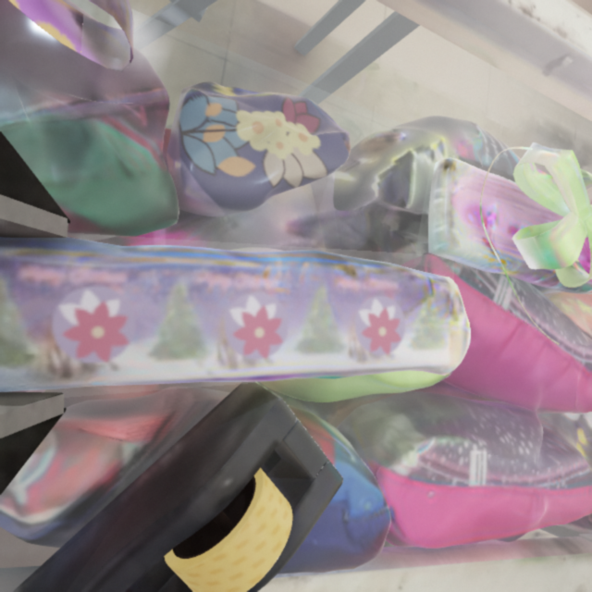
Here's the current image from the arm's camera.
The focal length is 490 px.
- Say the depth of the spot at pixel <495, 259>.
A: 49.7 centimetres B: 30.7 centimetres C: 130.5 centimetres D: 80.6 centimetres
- B
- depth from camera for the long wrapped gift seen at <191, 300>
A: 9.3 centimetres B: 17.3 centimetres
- B
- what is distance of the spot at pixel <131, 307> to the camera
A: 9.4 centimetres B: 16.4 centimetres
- B
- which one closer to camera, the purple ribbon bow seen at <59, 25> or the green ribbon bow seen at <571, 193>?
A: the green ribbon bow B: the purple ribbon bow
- B
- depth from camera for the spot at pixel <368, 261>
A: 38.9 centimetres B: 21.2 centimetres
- B
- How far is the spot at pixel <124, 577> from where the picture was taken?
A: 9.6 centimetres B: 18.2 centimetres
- B
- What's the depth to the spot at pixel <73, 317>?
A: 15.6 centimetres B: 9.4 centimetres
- A
